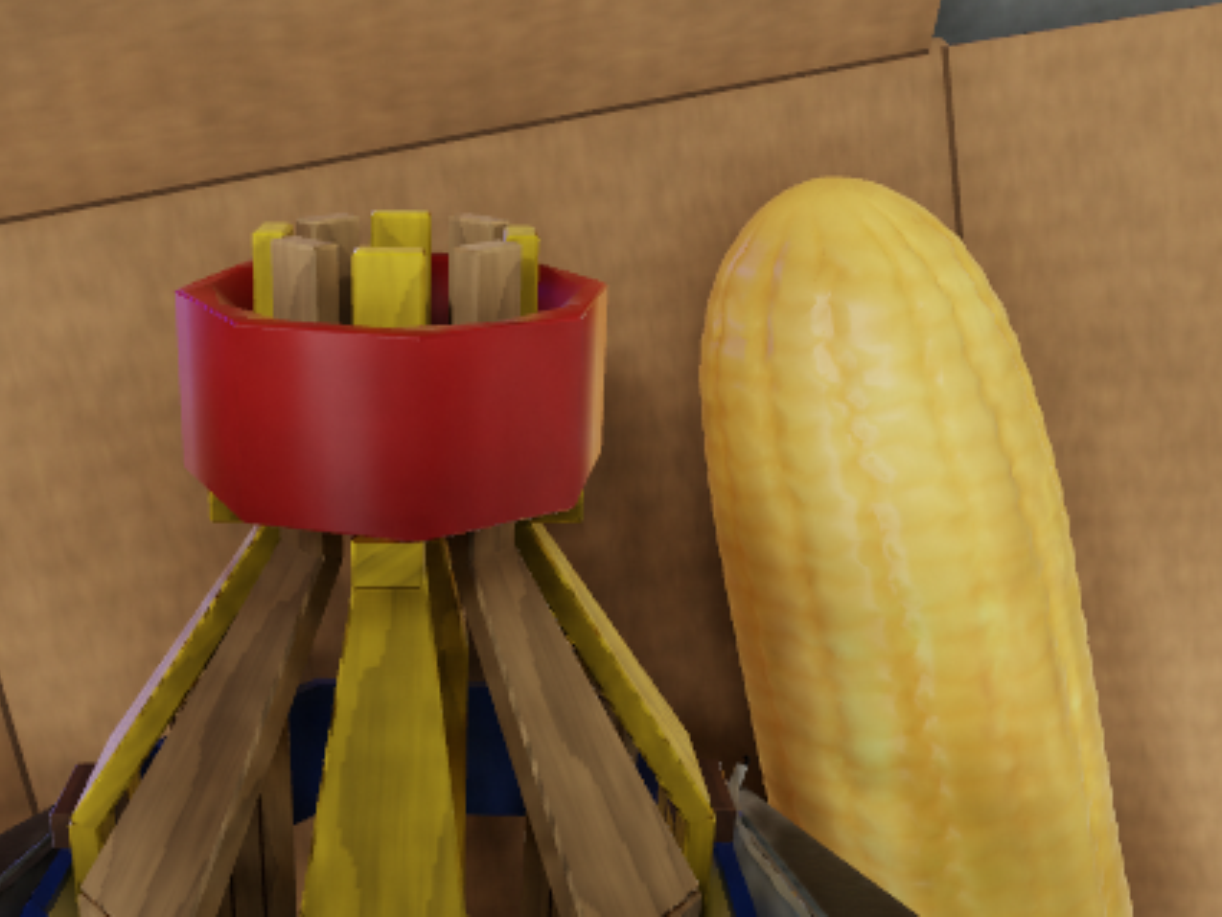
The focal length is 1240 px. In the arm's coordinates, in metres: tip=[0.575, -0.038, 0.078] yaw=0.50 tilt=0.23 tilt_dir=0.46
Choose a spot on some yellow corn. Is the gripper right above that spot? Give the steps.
Yellow corn: at (826, 392)
Spot straight below the gripper: (392, 769)
Error right in the picture ≈ 0.042 m
Error up in the picture ≈ 0.044 m
Picture right, in the arm's axes = (cos(yaw), sin(yaw)) = (cos(0.50), sin(0.50)) = (0.878, 0.479)
Picture up, in the arm's axes = (-sin(yaw), cos(yaw)) = (-0.479, 0.878)
Move = error right × picture right + error up × picture up = 0.042 × (0.878, 0.479) + 0.044 × (-0.479, 0.878) = (0.016, 0.059) m
Goal = tip + move = (0.575, -0.038) + (0.016, 0.059) = (0.591, 0.021) m
Length of the move = √(0.016² + 0.059²) = 0.061 m
Lined up (within 0.02 m)? 0.061 ≥ 0.02, so no
